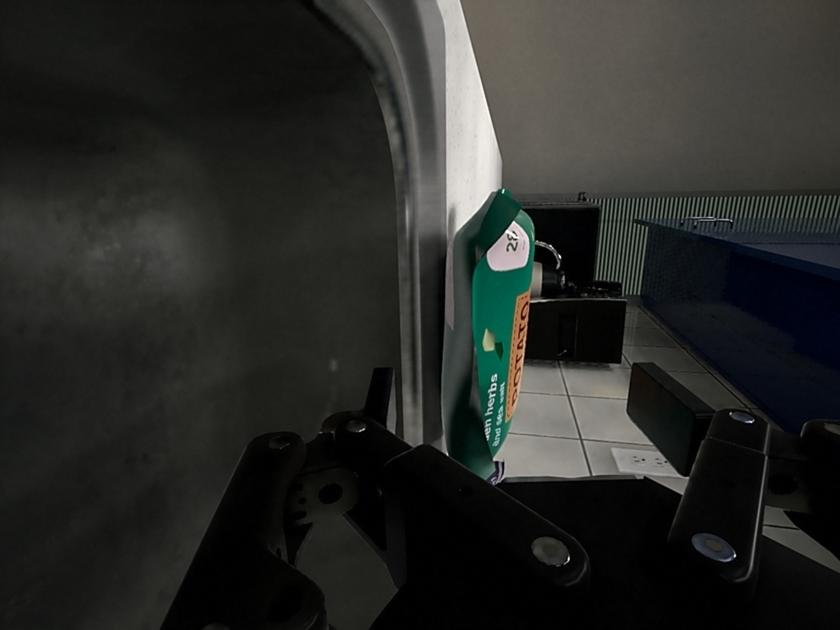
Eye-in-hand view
Query: What is the lateral distance, with direction, from the gripper tips to point [429, 236] in centimetres? Say it as you would aloud.
Result: Left by three centimetres.
Query: Shift the hand to face point [109, 310]: how much over and up or down in centimetres? Say it as you would aloud.
Result: Left by sixteen centimetres, up by two centimetres.
Query: Which way is point [95, 198], left or right of the gripper jaws?
Result: Left.
Query: Along the approach vector, what's the offset from the TCP to point [95, 198] in centimetres? Say it as you would aloud.
Result: Two centimetres.
Query: How far should the end effector advance along its axis to be level with point [429, 236] in centimetres? Say it as you would aloud.
Result: Six centimetres.
